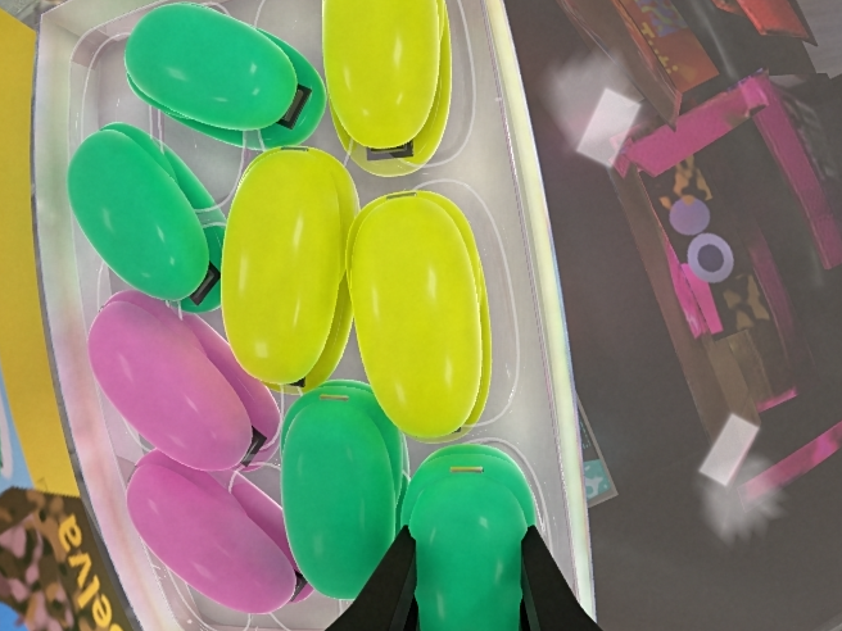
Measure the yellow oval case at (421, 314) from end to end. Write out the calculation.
Physical size ≈ 5.2 cm
Endpoints: (400, 192), (443, 435)
Apparent size = sqrt((443 - 400)^2 + (435 - 192)^2) = 247 px
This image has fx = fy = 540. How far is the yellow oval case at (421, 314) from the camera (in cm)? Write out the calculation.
Depth = focal length * physical size / apparent size = 540 * 5.2 / 247 = 11.4 cm
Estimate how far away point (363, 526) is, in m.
0.104
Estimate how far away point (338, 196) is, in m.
0.115
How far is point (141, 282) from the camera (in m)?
0.106
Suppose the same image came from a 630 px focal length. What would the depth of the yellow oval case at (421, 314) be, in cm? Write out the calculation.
Depth = focal length * physical size / apparent size = 630 * 5.2 / 247 = 13.3 cm
